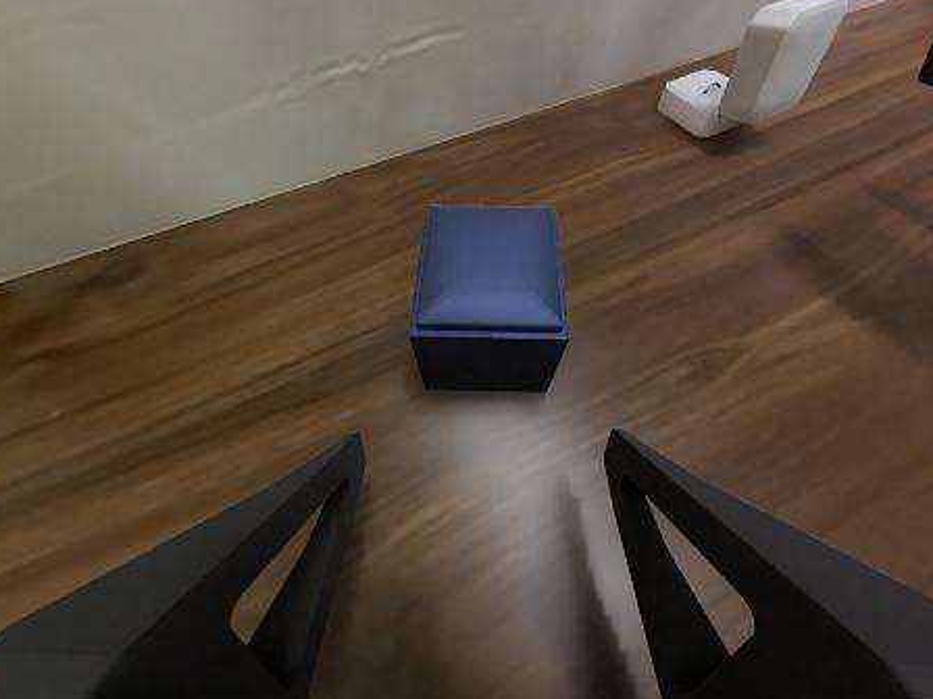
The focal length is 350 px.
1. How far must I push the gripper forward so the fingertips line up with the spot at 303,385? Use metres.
Estimated 0.053 metres.
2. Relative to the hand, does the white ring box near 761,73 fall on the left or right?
I'm going with right.
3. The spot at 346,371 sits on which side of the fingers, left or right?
The spot at 346,371? left.
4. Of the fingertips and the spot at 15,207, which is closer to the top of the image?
The spot at 15,207 is nearer the top of the image than the fingertips.
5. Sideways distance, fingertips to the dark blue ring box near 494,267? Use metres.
0.003 metres right.
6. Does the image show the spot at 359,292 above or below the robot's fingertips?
In the image, the spot at 359,292 is above the robot's fingertips.
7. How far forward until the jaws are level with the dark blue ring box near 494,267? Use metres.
Approximately 0.045 metres.
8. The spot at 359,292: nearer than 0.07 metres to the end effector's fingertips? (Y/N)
N
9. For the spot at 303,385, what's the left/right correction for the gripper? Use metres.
Around 0.087 metres left.
